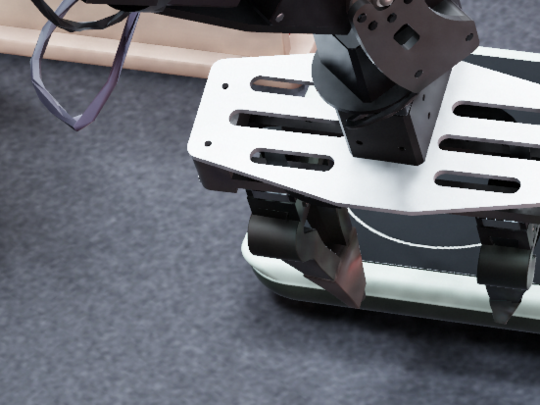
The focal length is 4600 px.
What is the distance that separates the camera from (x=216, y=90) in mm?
1708

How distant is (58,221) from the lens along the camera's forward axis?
1.901 metres

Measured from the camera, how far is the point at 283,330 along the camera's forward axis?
6.037 feet

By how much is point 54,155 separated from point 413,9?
1.234ft

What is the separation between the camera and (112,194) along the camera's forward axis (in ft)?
6.265

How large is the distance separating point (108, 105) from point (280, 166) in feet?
0.879

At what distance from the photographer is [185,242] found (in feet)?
6.180

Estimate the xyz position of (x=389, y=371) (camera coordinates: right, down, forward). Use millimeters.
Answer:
(47, 67, 1817)

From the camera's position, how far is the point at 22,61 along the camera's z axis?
1.977m

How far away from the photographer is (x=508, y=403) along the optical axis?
179.7 centimetres

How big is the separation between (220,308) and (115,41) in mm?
164

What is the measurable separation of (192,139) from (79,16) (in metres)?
0.275

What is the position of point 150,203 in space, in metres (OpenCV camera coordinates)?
(-0.049, 0.000, 1.903)

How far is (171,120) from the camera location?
193.9 cm

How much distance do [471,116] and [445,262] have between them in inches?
5.19

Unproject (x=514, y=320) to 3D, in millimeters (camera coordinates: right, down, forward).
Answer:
(95, 46, 1802)

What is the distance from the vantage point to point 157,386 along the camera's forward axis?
1825mm

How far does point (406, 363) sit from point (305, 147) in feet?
0.533
